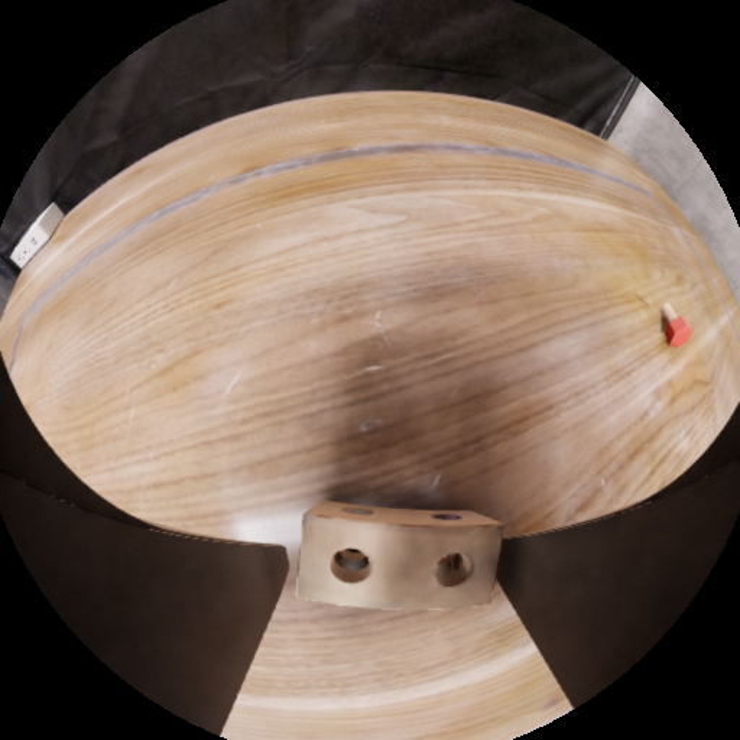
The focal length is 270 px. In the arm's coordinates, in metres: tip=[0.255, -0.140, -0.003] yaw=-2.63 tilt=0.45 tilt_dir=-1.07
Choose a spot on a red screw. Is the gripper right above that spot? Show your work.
Red screw: pixel (672, 334)
Going straight down, the gripper lands at: (390, 556)
Gap right in the picture ~ 0.225 m
Gap up in the picture ~ 0.100 m
Picture right, in the arm's axes = (cos(yaw), sin(yaw)) = (cos(-2.63), sin(-2.63)) = (-0.872, -0.490)
Picture up, in the arm's axes = (-sin(yaw), cos(yaw)) = (0.490, -0.872)
Move = gap right * picture right + gap up * picture up = 0.225 * (-0.872, -0.490) + 0.100 * (0.490, -0.872) = (-0.147, -0.197) m
Goal = tip + move = (0.255, -0.140) + (-0.147, -0.197) = (0.108, -0.337) m
Length of the move = sqrt((-0.147)**2 + (-0.197)**2) = 0.246 m
Lined up (within 0.02 m)? 0.246 >= 0.02, so no
